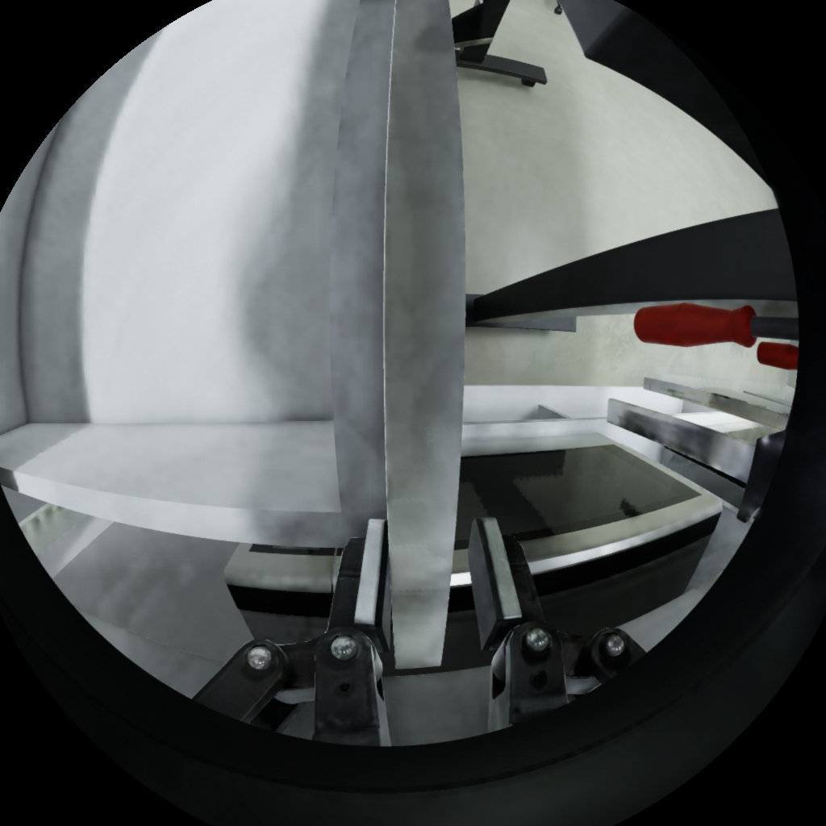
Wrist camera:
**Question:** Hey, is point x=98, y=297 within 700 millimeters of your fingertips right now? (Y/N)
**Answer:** Y

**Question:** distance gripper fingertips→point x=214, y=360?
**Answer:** 200 millimeters

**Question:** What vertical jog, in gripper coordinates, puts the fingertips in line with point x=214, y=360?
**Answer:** 24 millimeters up

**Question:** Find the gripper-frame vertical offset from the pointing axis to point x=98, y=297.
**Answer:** 95 millimeters up

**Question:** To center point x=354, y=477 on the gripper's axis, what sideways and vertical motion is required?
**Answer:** 25 millimeters left, 15 millimeters up

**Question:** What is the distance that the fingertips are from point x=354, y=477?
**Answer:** 32 millimeters

